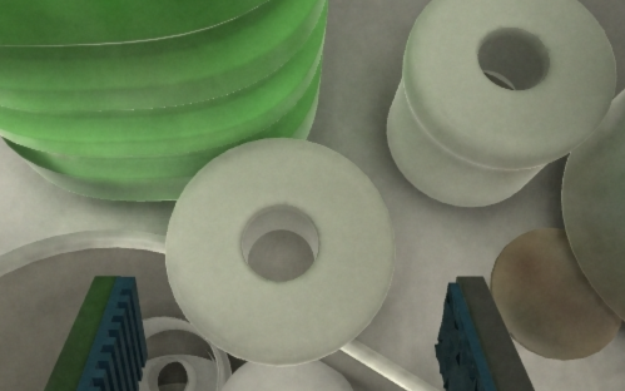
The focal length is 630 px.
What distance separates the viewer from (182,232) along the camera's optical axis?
0.503ft

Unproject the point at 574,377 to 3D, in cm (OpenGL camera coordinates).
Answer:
(8.1, -5.6, -19.9)

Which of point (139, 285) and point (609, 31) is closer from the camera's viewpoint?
point (609, 31)

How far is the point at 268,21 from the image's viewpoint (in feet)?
0.413

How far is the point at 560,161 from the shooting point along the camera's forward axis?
221 mm

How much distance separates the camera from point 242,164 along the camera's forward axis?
15.9 centimetres

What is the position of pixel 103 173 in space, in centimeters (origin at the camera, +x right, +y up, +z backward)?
(-5.9, 0.6, -17.5)

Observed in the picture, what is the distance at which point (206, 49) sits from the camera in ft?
0.404

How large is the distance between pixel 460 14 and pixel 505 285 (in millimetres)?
85

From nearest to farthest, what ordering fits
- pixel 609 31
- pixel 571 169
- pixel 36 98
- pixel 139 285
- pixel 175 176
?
pixel 36 98
pixel 175 176
pixel 571 169
pixel 609 31
pixel 139 285

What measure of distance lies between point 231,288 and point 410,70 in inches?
3.00

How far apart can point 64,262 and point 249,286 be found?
9.7cm

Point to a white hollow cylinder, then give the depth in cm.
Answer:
[315, 312], 14.9 cm

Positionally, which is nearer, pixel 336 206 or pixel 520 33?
pixel 336 206

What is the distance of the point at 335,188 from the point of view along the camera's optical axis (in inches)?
6.23

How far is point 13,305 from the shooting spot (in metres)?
0.227

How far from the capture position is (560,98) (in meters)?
0.169

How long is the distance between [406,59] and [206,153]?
0.061 meters
